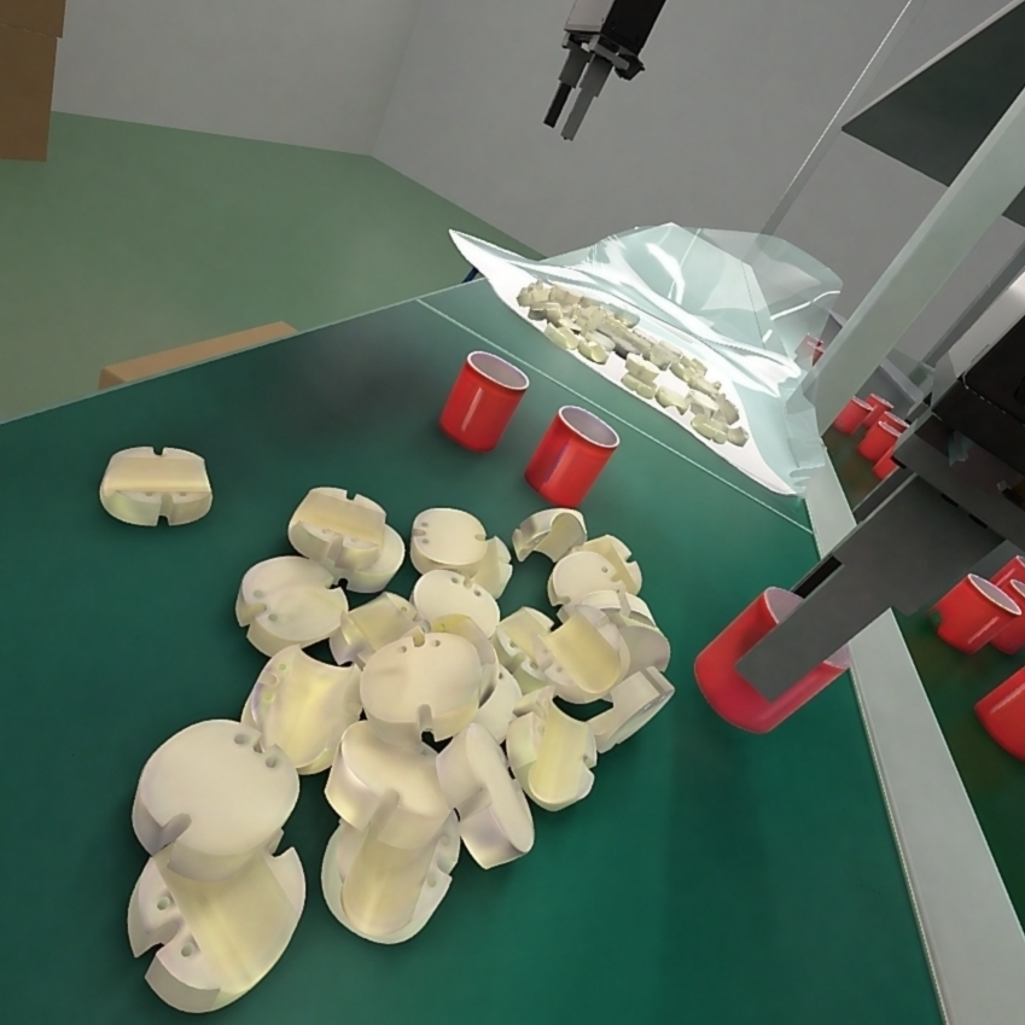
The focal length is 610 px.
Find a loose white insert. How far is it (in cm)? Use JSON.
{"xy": [184, 798], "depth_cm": 11.1}
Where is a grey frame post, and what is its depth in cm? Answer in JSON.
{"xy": [964, 199], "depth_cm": 48.9}
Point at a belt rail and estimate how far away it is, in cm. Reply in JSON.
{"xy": [949, 869], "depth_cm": 19.5}
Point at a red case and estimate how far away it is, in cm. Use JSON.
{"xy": [1011, 715], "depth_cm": 28.8}
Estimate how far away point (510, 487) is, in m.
0.27
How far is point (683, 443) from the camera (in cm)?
41.2
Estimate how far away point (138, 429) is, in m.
0.20
